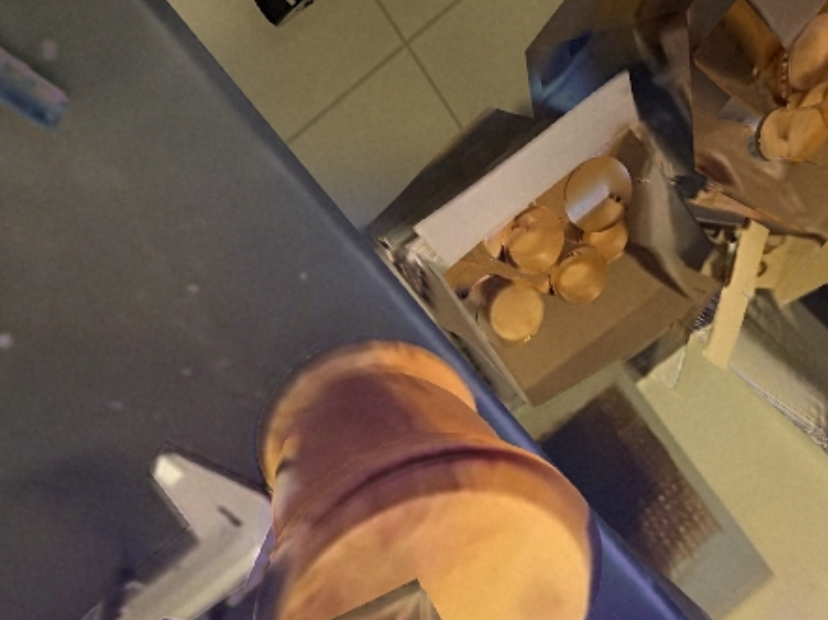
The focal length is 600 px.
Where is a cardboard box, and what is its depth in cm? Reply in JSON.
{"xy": [493, 186], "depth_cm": 66.7}
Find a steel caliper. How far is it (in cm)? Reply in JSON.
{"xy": [199, 493], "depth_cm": 22.1}
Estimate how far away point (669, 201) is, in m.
0.78
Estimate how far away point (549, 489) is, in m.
0.16
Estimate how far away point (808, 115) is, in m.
0.85
